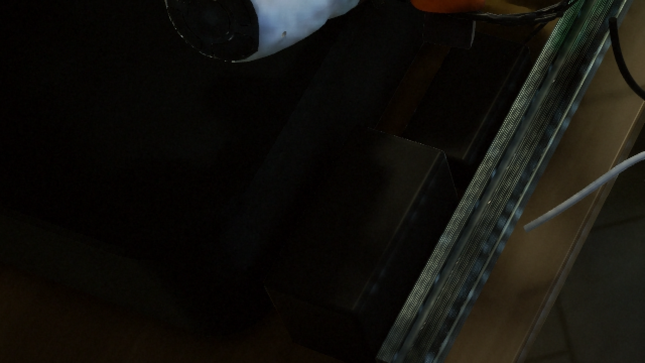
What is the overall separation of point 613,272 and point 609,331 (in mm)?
83

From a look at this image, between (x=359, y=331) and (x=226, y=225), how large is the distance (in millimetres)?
136

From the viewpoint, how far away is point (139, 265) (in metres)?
1.347

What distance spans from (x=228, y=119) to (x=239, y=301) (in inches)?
6.19

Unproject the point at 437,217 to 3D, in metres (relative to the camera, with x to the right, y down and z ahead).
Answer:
(0.092, 0.028, 1.418)

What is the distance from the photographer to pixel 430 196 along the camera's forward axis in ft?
4.568

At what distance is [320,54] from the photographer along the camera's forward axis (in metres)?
1.356

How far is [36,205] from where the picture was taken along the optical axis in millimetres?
1336

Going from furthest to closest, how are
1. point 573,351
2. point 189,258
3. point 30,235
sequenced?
point 573,351, point 30,235, point 189,258

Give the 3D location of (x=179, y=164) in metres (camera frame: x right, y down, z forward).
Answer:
(-0.106, -0.012, 1.326)

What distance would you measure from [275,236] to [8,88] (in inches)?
9.51

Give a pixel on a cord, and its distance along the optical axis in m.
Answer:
(641,93), 1.427 m

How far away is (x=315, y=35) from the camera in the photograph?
1.366 meters

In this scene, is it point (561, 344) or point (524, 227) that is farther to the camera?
point (561, 344)

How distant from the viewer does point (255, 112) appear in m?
1.338

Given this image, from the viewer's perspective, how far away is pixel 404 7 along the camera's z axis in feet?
4.907

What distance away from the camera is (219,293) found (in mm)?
1385

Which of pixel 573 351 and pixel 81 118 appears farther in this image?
pixel 573 351
